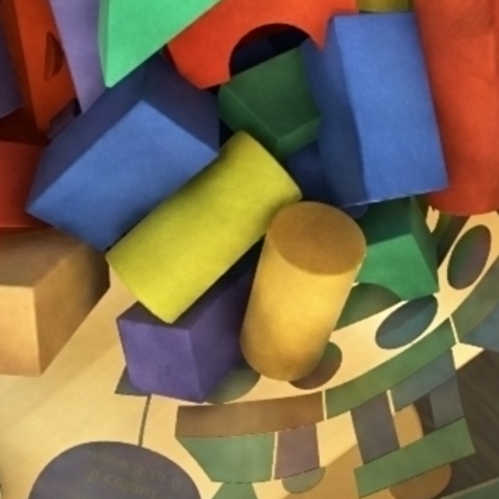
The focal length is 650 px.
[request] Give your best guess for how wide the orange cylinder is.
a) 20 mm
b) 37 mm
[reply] b)
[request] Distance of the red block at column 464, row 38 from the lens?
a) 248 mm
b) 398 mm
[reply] a)
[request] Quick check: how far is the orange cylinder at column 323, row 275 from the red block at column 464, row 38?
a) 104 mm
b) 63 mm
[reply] a)
